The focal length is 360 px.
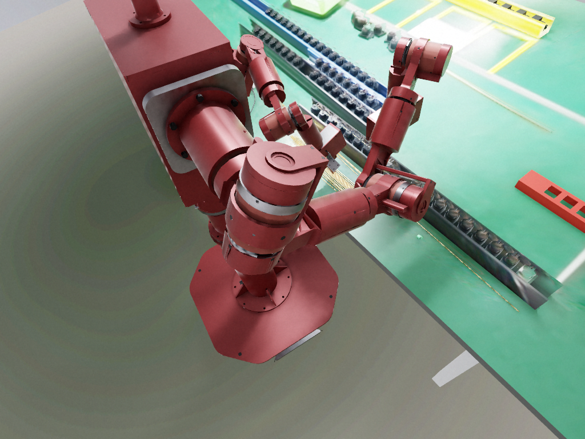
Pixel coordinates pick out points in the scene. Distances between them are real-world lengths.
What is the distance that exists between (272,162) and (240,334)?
1123mm

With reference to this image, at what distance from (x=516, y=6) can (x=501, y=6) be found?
0.178ft

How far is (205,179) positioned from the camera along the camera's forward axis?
0.493 m

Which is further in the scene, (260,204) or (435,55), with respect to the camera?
(435,55)

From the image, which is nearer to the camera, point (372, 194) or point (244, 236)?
point (244, 236)

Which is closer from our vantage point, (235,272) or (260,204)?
(260,204)

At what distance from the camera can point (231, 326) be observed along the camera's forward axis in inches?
55.29

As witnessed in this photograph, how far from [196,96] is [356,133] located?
71.1 centimetres

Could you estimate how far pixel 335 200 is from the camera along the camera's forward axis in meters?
0.578

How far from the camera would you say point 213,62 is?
21.33 inches

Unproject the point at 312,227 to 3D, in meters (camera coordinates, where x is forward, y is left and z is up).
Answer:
(0.545, -0.031, -0.012)

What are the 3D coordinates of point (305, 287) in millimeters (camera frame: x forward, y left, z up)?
(1452, -52, -276)

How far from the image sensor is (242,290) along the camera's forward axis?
56.43 inches

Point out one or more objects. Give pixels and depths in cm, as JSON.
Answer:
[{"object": "long blue rail", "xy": [285, 34], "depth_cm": 150.0}, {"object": "black rail", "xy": [530, 277], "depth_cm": 81.0}, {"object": "red rail", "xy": [536, 183], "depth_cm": 96.8}, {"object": "yellow rail", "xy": [490, 9], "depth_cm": 141.5}]

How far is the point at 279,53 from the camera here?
1.401 meters

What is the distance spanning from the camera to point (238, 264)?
1.565 feet

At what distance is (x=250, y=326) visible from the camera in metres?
1.396

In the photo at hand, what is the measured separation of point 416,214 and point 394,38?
1006 mm
